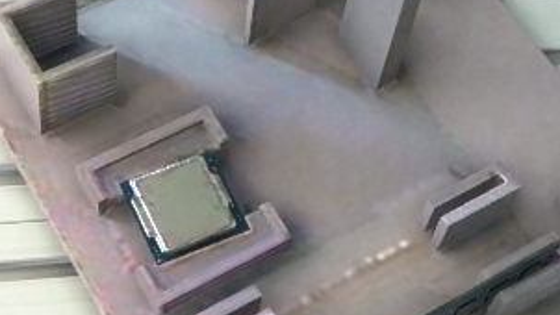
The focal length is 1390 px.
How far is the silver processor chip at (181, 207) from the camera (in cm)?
53.0
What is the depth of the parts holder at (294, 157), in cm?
59.1
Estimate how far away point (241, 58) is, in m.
0.574
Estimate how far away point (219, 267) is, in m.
0.509
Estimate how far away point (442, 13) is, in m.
0.600
